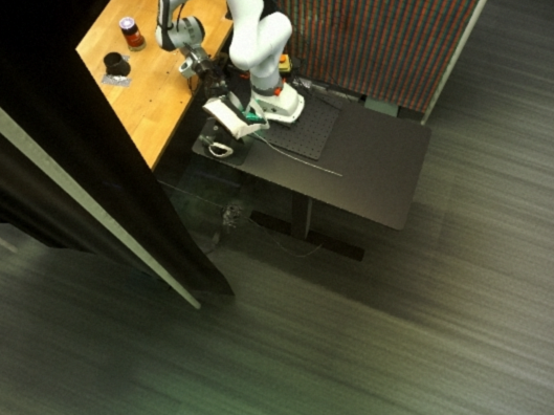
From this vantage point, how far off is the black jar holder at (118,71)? ~1.93 meters.
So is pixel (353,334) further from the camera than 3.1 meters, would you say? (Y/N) N.
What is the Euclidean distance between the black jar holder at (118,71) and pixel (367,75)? ~1.40 meters.
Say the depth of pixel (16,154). ~1.22 meters.
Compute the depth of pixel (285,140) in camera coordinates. ~1.82 meters.
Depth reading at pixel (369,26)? ~2.29 meters.
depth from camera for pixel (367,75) ~2.60 meters.
